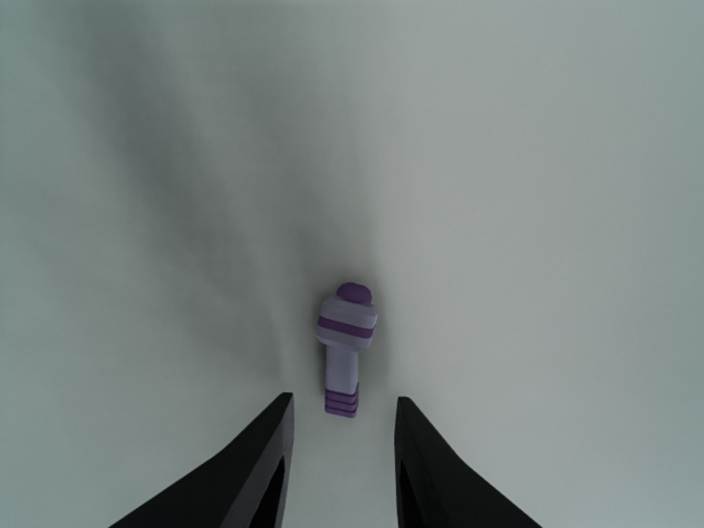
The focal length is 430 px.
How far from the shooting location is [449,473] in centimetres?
7.1

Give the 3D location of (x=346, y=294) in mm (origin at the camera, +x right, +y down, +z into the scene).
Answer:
(-1, 7, 104)

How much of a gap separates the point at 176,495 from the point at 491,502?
0.149 feet

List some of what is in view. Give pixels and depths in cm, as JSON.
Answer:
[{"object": "lavender earbud", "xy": [344, 334], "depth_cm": 10.2}]

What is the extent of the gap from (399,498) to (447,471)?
0.109 feet

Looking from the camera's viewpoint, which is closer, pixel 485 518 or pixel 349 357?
pixel 485 518

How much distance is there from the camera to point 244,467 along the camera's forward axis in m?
0.071

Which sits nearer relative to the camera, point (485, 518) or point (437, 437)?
point (485, 518)

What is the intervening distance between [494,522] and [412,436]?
2.7cm

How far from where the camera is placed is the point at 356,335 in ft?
0.332

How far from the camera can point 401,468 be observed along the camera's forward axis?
0.099 meters

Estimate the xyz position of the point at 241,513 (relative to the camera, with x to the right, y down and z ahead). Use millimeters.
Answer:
(-17, 38, 66)

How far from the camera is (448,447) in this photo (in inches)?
3.17

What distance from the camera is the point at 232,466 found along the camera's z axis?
71 millimetres

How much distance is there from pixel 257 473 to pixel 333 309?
4.0 cm

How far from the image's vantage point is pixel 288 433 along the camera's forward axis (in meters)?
0.103

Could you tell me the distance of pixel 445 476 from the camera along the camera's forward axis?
0.070 meters

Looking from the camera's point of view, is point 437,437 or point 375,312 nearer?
point 437,437
